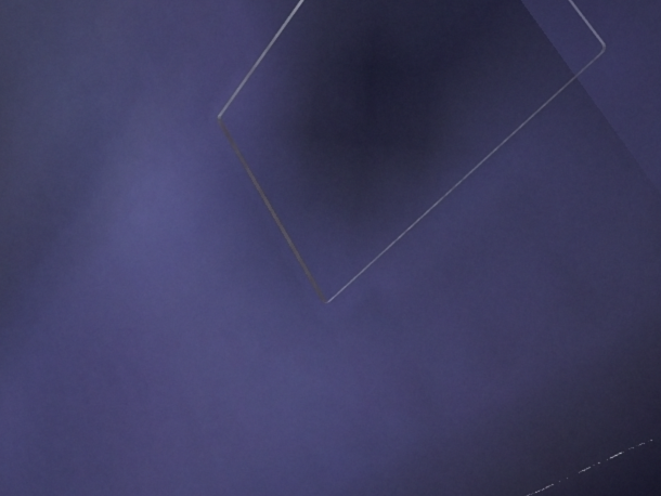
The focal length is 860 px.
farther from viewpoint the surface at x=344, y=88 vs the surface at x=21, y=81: surface at x=21, y=81
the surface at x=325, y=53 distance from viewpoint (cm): 25.3
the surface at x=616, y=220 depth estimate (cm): 20.1
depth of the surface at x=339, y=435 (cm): 28.1
